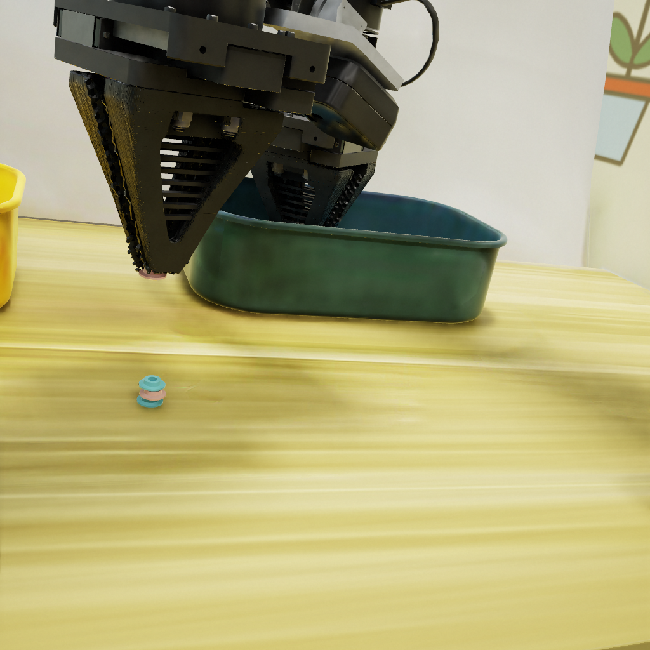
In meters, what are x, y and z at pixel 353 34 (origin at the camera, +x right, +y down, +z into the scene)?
(0.011, -0.115, 0.291)

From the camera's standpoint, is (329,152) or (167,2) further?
(329,152)

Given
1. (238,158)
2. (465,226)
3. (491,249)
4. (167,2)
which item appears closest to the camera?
(167,2)

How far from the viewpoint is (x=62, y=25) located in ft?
0.929

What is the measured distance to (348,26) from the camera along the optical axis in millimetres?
288

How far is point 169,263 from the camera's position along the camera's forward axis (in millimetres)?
303

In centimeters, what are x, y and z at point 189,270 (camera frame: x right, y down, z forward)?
(-8.8, -3.6, 47.4)

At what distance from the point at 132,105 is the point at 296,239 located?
19.9cm

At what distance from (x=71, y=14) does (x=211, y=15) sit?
2.94 inches

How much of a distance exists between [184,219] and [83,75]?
0.065 m

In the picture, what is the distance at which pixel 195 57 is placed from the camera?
0.754 feet

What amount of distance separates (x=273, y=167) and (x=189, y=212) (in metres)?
0.182

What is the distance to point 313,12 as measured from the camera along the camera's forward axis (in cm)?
34.1

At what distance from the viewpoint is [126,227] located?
0.981 feet

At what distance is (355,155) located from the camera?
468mm

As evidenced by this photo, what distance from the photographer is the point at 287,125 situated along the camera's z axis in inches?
17.29

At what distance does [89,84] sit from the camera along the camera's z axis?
270 millimetres

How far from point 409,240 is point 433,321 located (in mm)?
65

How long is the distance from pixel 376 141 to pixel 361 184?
183 millimetres

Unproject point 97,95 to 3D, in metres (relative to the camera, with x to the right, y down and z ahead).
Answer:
(-0.084, -0.085, 0.272)

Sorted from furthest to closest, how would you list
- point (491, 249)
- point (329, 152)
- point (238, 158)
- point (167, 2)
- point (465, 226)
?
point (465, 226) → point (491, 249) → point (329, 152) → point (238, 158) → point (167, 2)

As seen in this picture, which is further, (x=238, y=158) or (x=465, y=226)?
(x=465, y=226)
